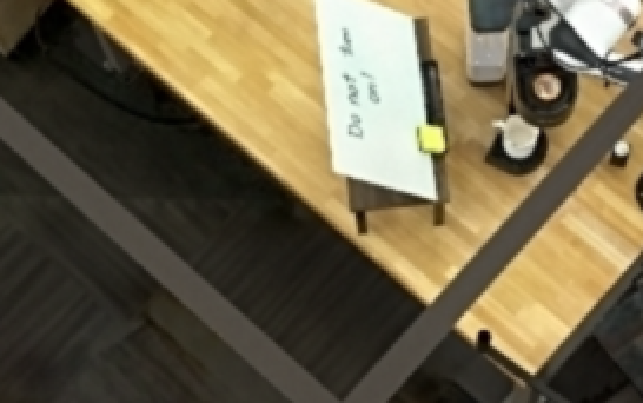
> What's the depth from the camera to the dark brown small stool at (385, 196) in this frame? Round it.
The distance from the camera to the dark brown small stool at (385, 196) is 3.3 m.
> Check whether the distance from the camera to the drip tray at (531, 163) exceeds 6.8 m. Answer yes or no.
no
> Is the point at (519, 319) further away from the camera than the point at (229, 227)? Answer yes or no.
no
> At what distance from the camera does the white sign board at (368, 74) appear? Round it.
From the look of it, the white sign board at (368, 74) is 3.2 m from the camera.
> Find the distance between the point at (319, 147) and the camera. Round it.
The point at (319, 147) lies at roughly 3.6 m from the camera.
